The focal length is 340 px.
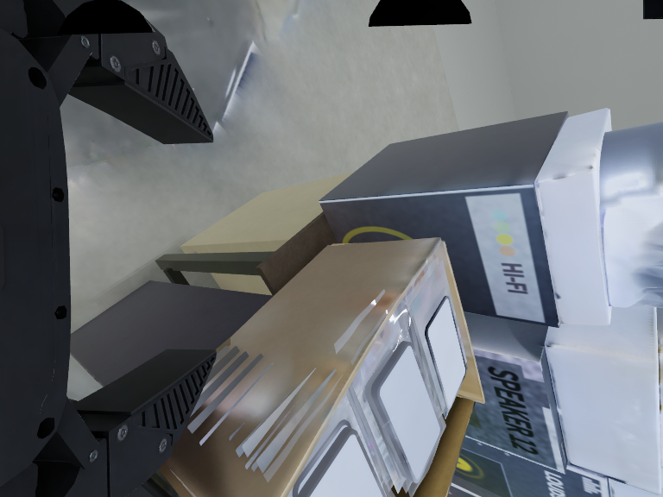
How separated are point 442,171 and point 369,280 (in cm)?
24.6

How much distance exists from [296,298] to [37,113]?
425 millimetres

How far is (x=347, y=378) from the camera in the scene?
11.72 inches

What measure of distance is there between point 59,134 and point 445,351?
479 mm

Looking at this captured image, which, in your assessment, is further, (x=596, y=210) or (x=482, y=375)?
(x=482, y=375)

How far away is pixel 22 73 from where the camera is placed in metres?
0.062

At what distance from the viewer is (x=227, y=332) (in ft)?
1.741

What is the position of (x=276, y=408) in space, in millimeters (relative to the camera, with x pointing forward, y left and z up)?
(302, 49, -143)

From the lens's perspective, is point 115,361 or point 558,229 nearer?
point 558,229

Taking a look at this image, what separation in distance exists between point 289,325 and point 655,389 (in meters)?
0.484

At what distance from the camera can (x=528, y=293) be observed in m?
0.501

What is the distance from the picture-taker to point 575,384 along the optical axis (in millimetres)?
507

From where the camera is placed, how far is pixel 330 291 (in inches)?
17.95

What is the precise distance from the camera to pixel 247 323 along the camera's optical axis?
18.59 inches

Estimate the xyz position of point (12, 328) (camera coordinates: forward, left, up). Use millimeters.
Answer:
(60, 57, -14)

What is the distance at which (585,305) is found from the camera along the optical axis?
45.9cm

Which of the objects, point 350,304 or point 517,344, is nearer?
point 350,304
